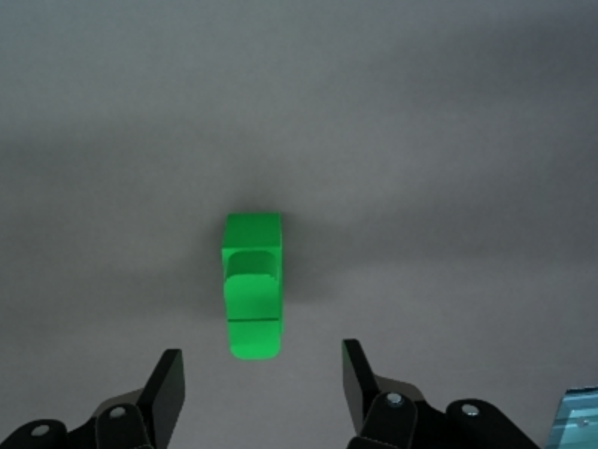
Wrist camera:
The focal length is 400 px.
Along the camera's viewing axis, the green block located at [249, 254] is twenty-one centimetres out.
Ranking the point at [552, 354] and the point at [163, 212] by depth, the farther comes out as the point at [552, 354].
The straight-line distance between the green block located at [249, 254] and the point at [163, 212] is seven centimetres.
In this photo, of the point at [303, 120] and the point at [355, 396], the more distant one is the point at [303, 120].
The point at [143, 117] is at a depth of twenty-one centimetres.
